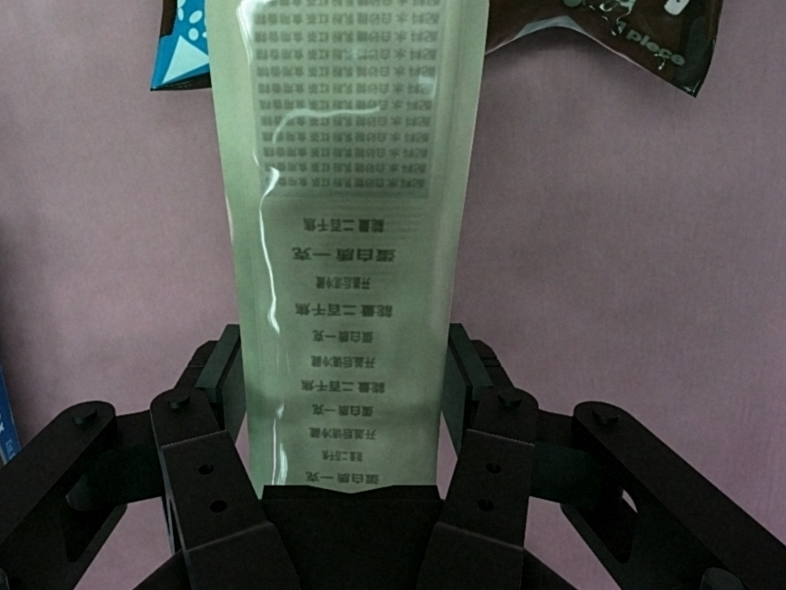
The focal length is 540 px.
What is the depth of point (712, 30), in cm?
17.3
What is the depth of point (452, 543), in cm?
7.4
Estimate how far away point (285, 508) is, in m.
0.091
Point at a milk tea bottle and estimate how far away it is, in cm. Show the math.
Pixel: (327, 214)
Opposite edges: (230, 231), (461, 217)
Apparent span = sqrt((461 - 230)^2 + (231 - 217)^2) = 231 px
True span: about 5.0 cm
Depth = focal length * true span / apparent span = 540 * 5.0 / 231 = 11.7 cm
